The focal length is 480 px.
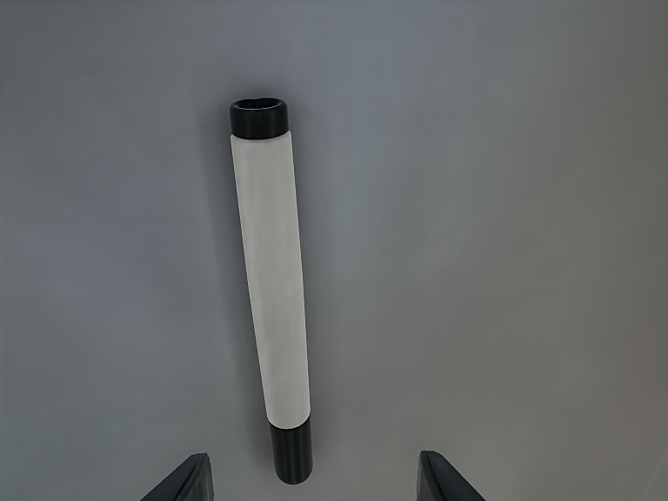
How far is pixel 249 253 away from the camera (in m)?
0.092

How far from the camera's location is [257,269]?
0.305 ft

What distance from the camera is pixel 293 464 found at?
0.122 metres

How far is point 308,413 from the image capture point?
11.8 centimetres

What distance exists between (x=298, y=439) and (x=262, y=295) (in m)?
0.044

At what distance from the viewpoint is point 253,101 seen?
85mm

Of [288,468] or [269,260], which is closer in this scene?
[269,260]

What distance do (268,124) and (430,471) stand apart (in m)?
0.067

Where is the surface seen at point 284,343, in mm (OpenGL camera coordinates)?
(-10, -20, -102)

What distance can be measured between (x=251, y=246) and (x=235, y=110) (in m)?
0.025

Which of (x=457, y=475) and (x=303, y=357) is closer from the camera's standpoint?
(x=457, y=475)

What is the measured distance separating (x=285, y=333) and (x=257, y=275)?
15mm

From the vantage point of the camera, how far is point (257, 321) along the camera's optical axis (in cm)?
10.0

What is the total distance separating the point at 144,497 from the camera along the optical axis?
0.248ft

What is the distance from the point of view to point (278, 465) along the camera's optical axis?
124mm

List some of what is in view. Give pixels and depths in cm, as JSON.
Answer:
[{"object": "white marker", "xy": [252, 143], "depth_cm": 8.0}, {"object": "black cap", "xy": [298, 448], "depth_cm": 12.0}]

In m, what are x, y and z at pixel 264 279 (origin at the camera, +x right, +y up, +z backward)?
(-0.013, -0.006, -0.093)

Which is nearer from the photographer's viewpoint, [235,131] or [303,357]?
[235,131]
